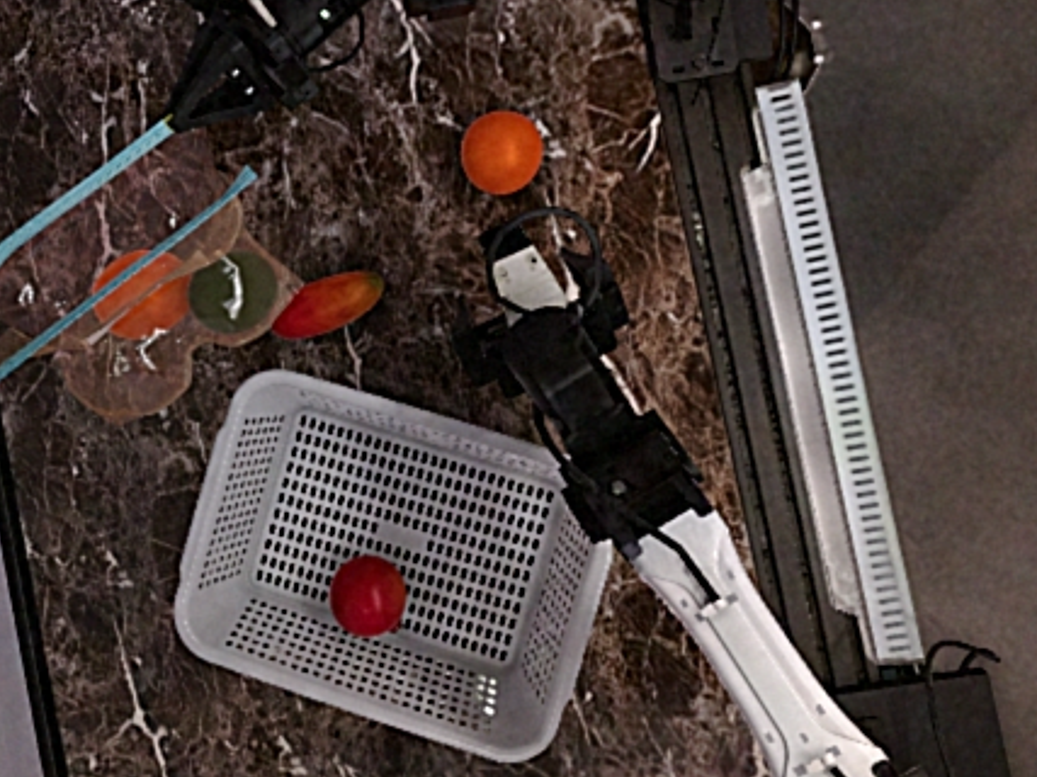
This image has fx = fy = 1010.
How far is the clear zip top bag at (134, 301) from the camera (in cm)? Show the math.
Real size: about 16.6 cm
Edges: (58, 201), (191, 377)
Size in the image = sqrt((191 - 58)^2 + (377 - 201)^2) = 221 px
Distance = focal length * real size / size in the image = 1010 * 16.6 / 221 = 75.9 cm
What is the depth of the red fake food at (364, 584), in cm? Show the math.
Real size: about 7.1 cm
Edges: (359, 556), (375, 635)
Size in the image = sqrt((375 - 359)^2 + (635 - 556)^2) = 81 px
Distance = focal length * real size / size in the image = 1010 * 7.1 / 81 = 88.5 cm
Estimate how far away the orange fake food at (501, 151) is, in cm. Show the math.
Real size: about 7.4 cm
Edges: (501, 112), (501, 194)
Size in the image = 194 - 112 = 82 px
Distance = focal length * real size / size in the image = 1010 * 7.4 / 82 = 91.1 cm
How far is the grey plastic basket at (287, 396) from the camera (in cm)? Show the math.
Real size: about 35.7 cm
Edges: (196, 502), (592, 626)
Size in the image = sqrt((592 - 196)^2 + (626 - 502)^2) = 415 px
Distance = focal length * real size / size in the image = 1010 * 35.7 / 415 = 86.9 cm
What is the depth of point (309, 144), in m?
0.994
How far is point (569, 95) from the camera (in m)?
0.962
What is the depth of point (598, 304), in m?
0.790
